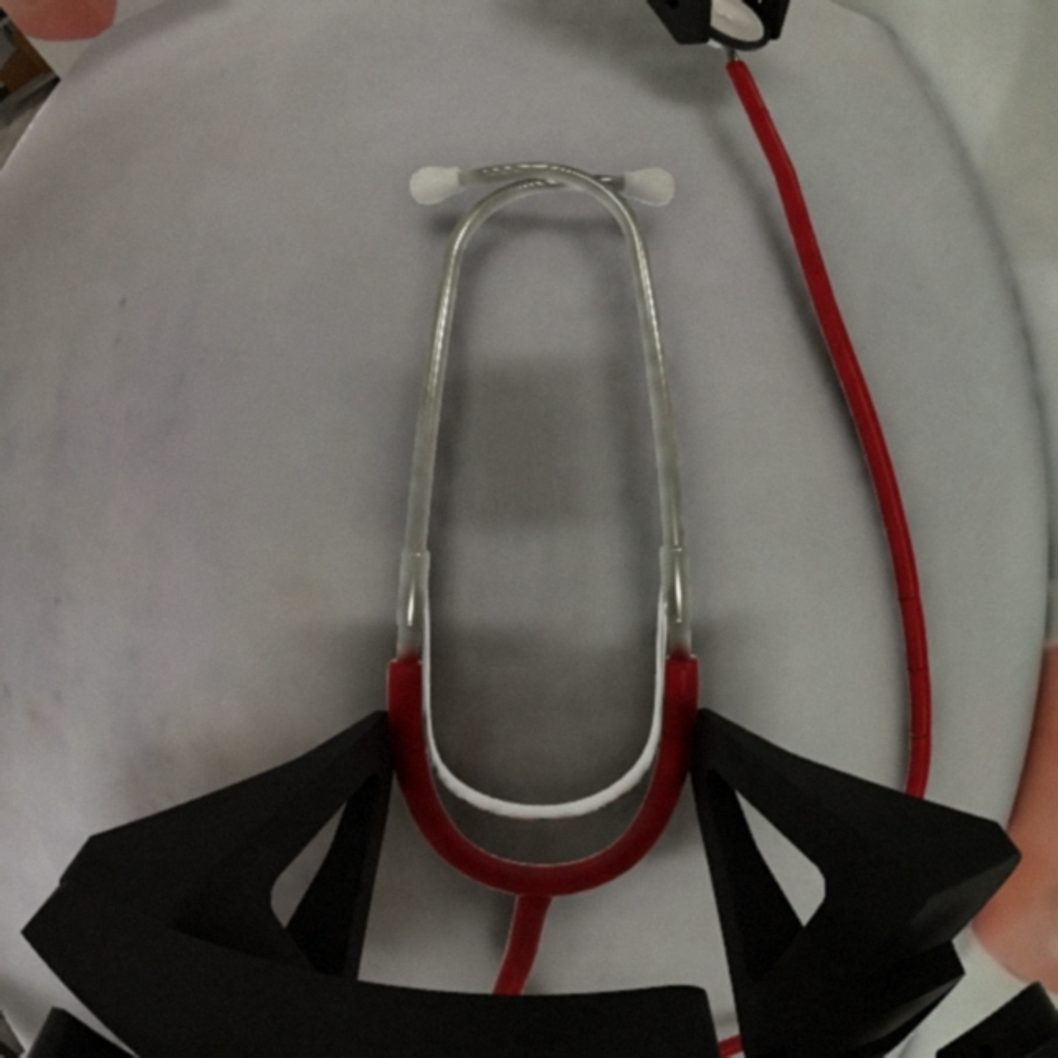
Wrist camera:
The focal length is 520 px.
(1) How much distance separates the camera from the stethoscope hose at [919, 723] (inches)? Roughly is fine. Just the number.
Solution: 5
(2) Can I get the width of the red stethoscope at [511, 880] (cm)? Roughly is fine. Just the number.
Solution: 6
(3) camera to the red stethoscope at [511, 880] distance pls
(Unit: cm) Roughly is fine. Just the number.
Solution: 10
